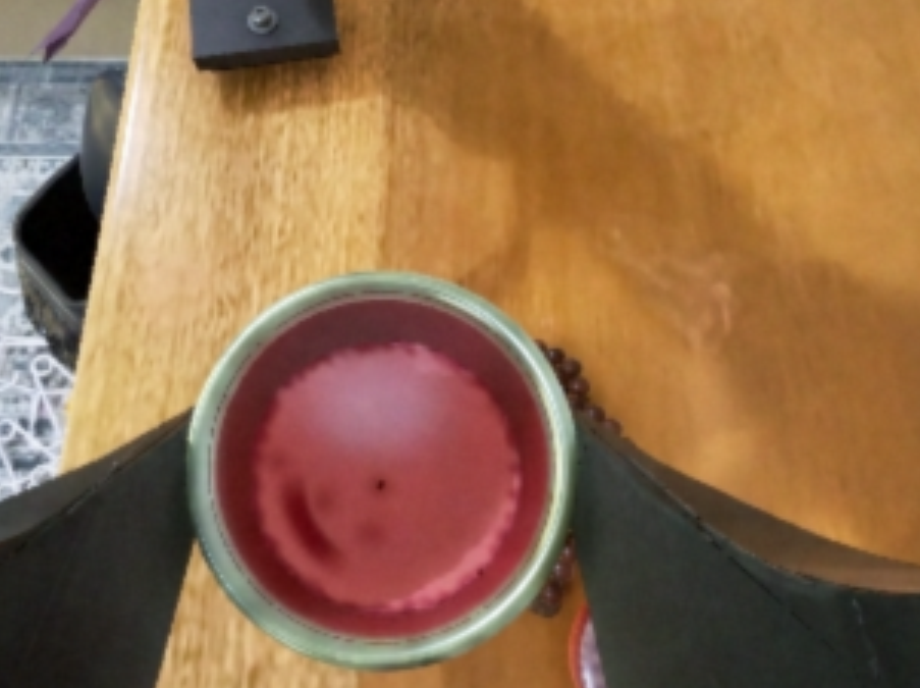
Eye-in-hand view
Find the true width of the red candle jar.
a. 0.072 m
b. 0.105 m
a.
